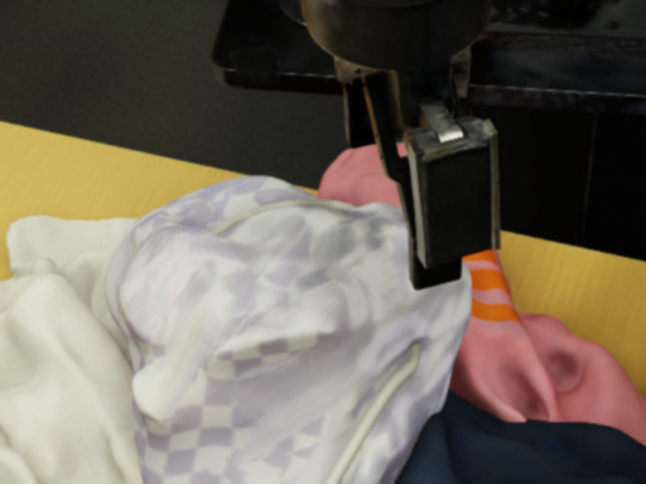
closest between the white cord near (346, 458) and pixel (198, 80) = The white cord near (346, 458).
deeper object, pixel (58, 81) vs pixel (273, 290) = Pixel (58, 81).
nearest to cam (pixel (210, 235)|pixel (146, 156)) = Pixel (210, 235).
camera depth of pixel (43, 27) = 215 cm.
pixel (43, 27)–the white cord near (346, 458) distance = 164 cm.
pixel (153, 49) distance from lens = 209 cm.
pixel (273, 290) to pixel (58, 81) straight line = 149 cm.
